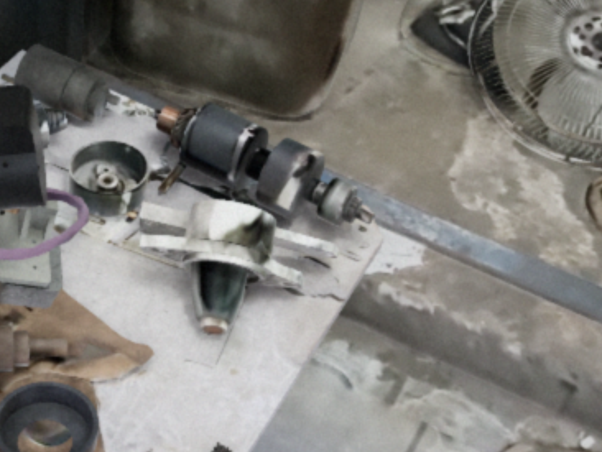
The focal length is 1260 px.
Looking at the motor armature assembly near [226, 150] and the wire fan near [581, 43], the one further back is the wire fan.
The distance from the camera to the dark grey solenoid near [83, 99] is 45.2 inches.
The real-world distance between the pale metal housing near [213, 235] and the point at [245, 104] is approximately 31.7 inches.
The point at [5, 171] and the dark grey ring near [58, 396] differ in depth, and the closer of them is the point at [5, 171].
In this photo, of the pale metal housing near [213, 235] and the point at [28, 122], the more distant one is the pale metal housing near [213, 235].
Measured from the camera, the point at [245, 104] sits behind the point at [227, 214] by 30.7 inches.
